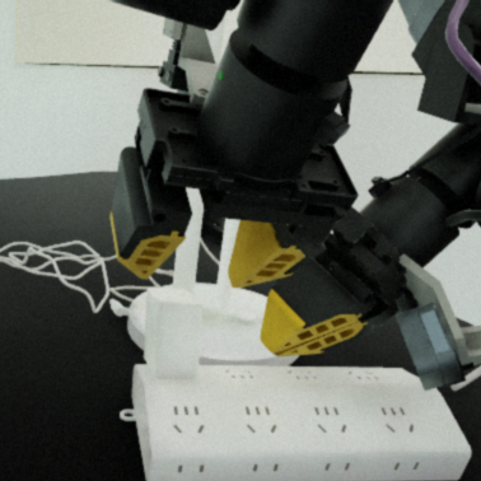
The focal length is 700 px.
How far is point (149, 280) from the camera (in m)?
0.703
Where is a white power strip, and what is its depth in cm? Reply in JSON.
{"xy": [196, 444], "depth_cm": 40.7}
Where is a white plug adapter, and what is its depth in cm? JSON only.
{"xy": [162, 327], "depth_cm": 44.8}
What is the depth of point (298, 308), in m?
0.452
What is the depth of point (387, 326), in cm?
65.8
